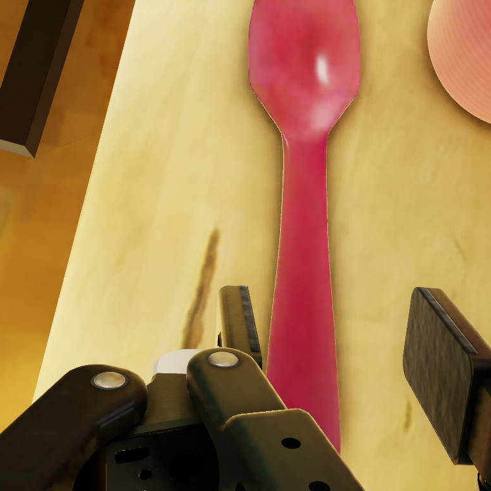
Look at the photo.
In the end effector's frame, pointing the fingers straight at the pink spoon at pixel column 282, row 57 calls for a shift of 0.3 cm to the left and 5.2 cm up.
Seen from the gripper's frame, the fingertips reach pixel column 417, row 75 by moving 3.9 cm to the right, 4.7 cm up and 7.7 cm forward.
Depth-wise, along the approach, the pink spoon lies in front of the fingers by 7.5 cm.
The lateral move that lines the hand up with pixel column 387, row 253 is 2.7 cm to the right.
